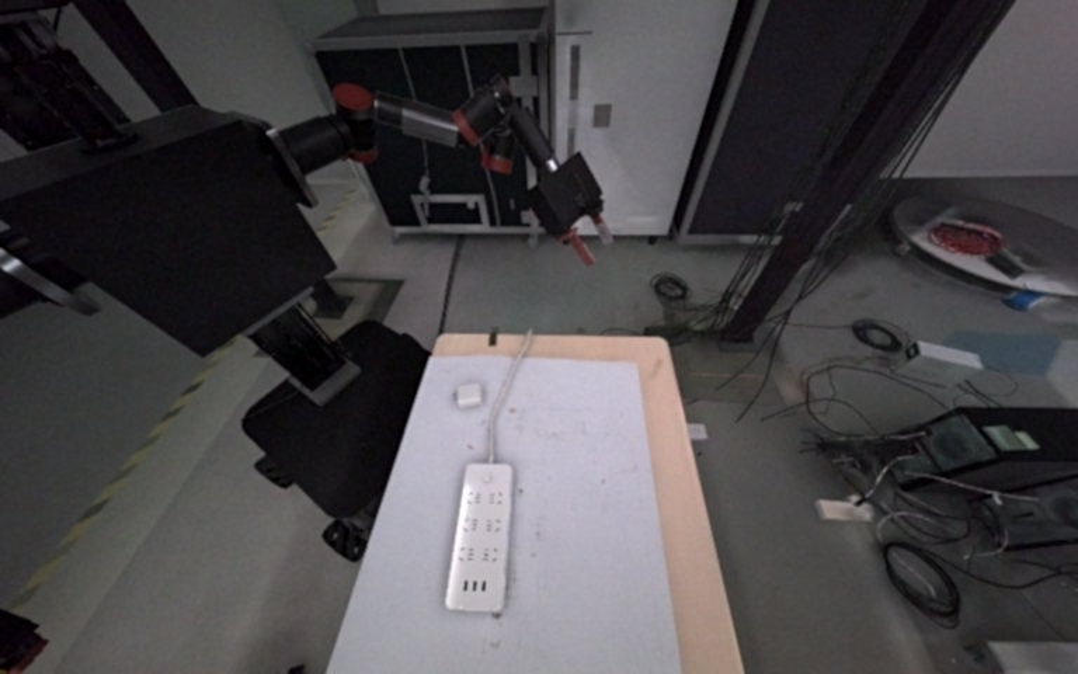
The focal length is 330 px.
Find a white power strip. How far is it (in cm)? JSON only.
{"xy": [490, 493], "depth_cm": 59.3}
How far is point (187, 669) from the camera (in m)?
0.958
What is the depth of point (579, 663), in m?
0.474
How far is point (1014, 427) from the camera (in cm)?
95.1
